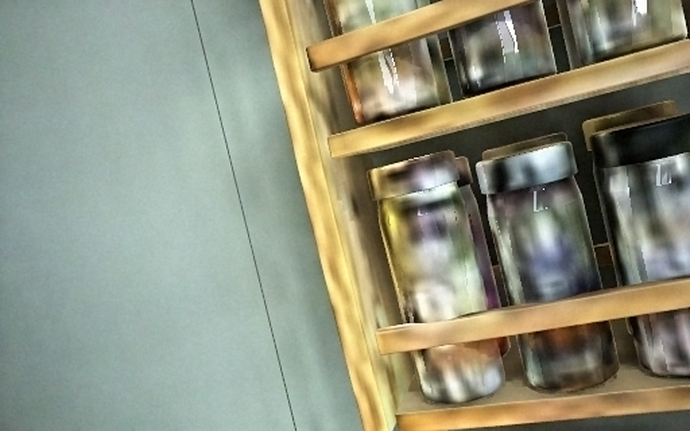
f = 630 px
When you look at this photo, can you tell me which of the two, point (266, 142) or point (453, 195), is positioned farther away from the camera that took it? Tell me briefly.
=> Point (266, 142).
Compute the depth of point (258, 210) in camera coordinates. Give it in cm. Tell me briefly.
=> Roughly 38.8 centimeters from the viewpoint.
How much distance lies between point (59, 311) and the spice jar near (410, 225), point to point, in cm? Tell me briefly.
=> About 28.6 centimeters.
What is the direct line distance between point (348, 108) and point (258, 210), in cm? Tell me briefly.
=> Around 9.2 centimeters, point to point.
Could you tell me how far apart point (266, 142) and point (453, 195) really are, in cm? Answer in a sentence.
=> I get 14.6 centimeters.
Depth-wise, which is further back, point (59, 311) or the spice jar near (410, 225)? Answer in a sentence.
=> It would be point (59, 311).
